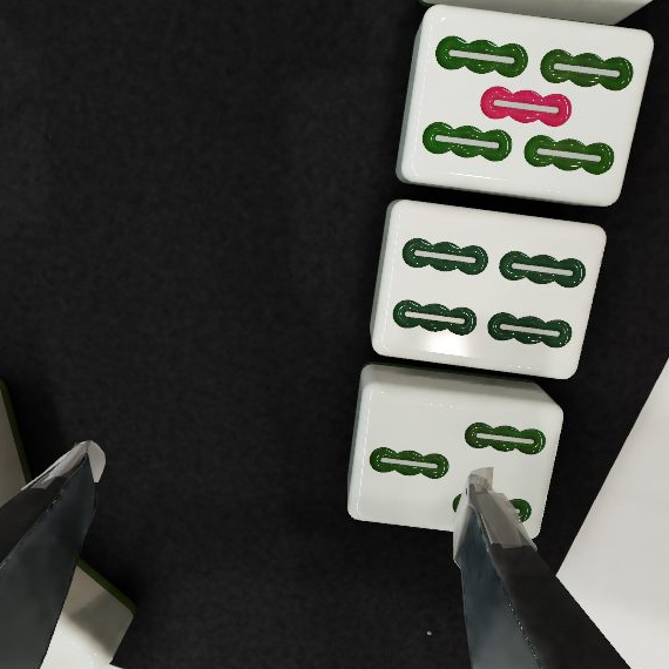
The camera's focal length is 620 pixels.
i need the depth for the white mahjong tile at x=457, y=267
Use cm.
12.8 cm
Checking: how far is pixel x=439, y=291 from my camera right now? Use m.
0.129 m
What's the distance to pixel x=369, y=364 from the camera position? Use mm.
151 mm
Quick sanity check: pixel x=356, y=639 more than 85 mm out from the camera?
yes
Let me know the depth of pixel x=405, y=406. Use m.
0.135 m
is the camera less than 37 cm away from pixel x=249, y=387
yes
